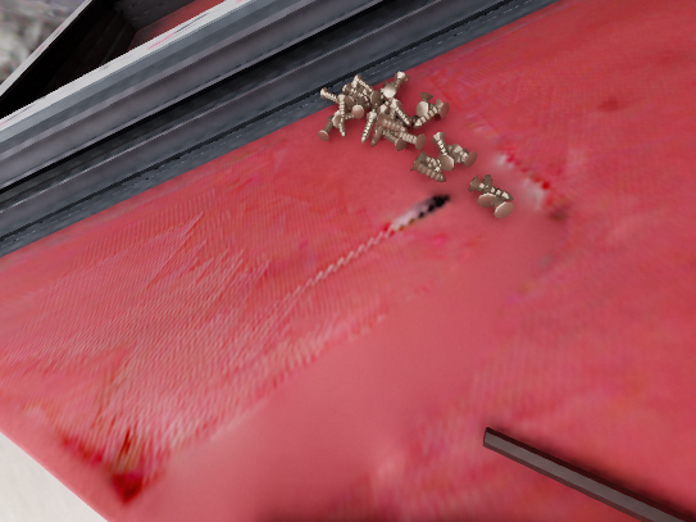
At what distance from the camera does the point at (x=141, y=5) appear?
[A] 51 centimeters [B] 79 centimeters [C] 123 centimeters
A
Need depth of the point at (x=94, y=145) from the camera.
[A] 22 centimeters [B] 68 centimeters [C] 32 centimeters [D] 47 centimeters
A
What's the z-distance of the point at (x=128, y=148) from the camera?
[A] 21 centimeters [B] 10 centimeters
A
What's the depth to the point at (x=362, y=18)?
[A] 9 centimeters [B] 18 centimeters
B
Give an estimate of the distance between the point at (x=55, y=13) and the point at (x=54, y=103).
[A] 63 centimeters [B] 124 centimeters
A
